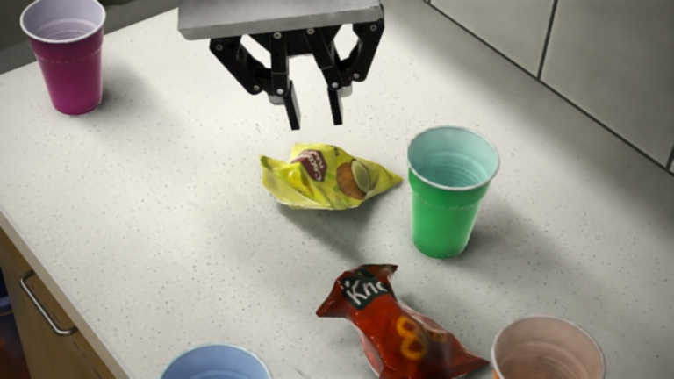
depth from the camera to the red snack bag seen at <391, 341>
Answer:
925 mm
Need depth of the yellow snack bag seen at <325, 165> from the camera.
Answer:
1082 mm
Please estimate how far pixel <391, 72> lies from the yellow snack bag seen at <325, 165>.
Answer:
260 mm
